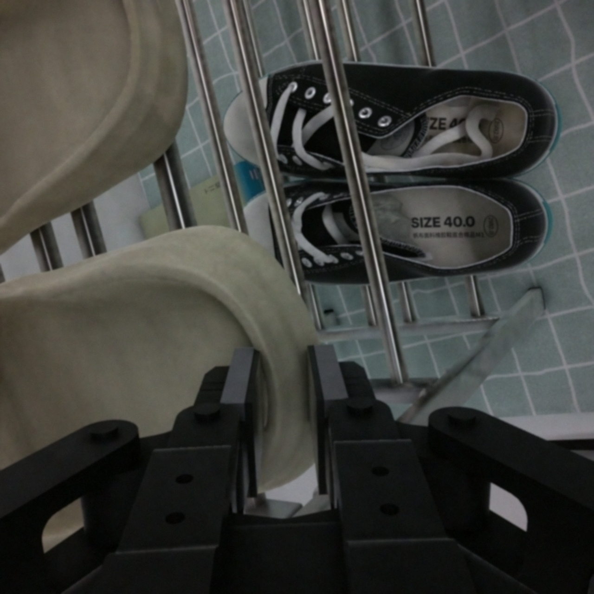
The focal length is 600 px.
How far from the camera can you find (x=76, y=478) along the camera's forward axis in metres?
0.097

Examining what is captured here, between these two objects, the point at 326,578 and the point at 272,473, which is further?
the point at 272,473

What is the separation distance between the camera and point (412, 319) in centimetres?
51.8

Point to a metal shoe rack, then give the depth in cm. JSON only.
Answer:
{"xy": [491, 345], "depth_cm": 40.6}

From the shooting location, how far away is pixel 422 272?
442 millimetres

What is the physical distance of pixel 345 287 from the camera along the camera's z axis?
24.98 inches

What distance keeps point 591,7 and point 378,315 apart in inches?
11.61

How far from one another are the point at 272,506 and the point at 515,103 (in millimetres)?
266

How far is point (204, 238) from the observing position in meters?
0.168

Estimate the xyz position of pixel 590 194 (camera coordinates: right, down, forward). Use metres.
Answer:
(0.233, -0.081, 0.479)

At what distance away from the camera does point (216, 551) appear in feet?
0.224

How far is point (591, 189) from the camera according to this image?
478mm

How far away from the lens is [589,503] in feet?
0.279

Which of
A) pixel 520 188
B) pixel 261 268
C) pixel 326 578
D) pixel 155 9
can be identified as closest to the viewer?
pixel 326 578

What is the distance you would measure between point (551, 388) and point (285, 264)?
28.9 centimetres

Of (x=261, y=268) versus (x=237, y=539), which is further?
(x=261, y=268)

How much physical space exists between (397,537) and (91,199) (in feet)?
0.710

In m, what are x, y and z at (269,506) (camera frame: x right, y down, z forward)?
(-0.011, 0.088, 0.255)
